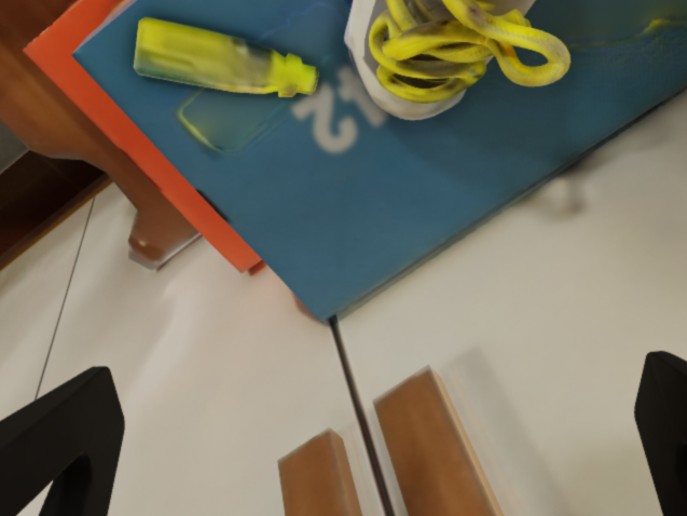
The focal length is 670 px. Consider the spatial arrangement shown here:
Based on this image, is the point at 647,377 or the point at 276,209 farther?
the point at 276,209

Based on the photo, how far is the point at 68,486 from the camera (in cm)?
10.4

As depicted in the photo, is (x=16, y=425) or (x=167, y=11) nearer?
(x=16, y=425)

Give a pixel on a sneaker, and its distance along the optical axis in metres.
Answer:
[450,49], 0.274 metres

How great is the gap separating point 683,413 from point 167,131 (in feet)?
0.98

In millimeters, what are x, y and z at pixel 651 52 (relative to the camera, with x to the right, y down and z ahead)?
(172, -115, 379)

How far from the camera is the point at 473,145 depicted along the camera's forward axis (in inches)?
15.24

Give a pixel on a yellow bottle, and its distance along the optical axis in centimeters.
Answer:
[208,50], 32.3 centimeters

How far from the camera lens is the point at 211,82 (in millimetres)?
332

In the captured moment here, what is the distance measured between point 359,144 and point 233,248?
0.634 feet

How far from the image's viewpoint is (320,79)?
1.143 ft

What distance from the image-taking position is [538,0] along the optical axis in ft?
1.15

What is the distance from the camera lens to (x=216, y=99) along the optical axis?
343mm

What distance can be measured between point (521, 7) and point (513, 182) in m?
0.16

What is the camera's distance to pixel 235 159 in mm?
362

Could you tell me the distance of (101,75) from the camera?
327 millimetres

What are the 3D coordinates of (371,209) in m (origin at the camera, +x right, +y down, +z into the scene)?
(0.016, -0.028, 0.396)

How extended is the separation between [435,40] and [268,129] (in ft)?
0.41

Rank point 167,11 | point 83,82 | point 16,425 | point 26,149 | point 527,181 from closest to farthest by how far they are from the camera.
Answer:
point 16,425, point 167,11, point 527,181, point 83,82, point 26,149
